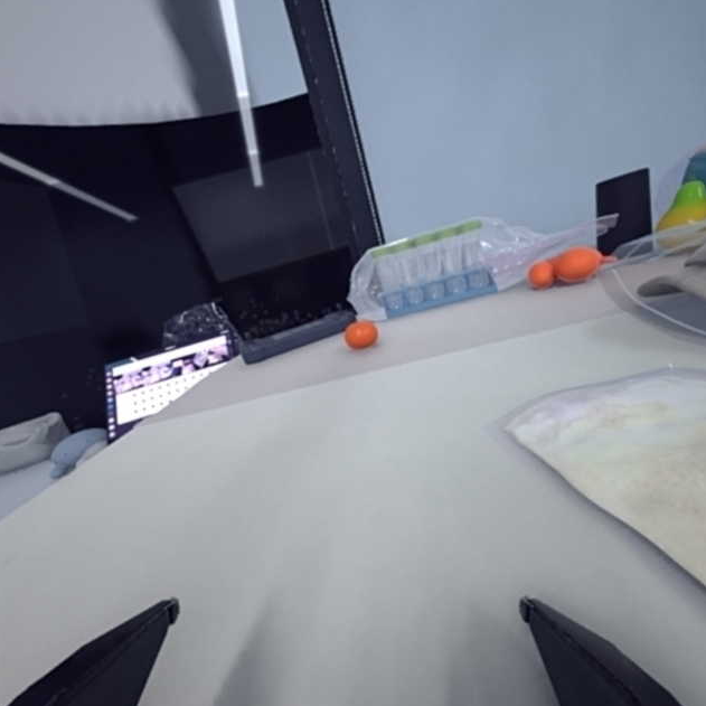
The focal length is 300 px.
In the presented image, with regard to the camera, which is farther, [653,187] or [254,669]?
[653,187]

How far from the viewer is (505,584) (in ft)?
0.290

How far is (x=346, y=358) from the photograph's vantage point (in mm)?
371

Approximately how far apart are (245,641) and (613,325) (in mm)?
312

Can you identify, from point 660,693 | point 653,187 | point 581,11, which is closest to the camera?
point 660,693

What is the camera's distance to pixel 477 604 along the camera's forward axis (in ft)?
0.281

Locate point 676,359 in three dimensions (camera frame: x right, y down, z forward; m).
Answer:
(0.189, 0.004, 0.174)

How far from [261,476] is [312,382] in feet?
0.485

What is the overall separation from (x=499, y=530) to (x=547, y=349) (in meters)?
0.178

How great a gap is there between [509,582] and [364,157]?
89.3 centimetres

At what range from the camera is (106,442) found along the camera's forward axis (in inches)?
28.49

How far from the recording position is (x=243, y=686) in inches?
3.26

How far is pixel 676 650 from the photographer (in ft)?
0.218

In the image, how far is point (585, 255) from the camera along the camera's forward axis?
38.6cm

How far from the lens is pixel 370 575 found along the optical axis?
102mm

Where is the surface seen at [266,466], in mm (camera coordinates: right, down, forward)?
(-54, 71, 187)

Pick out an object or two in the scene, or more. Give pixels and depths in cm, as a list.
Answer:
- small orange ball (365, 331): 37.3 cm
- black handheld controller (260, 354): 48.3 cm

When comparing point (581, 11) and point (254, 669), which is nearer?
point (254, 669)
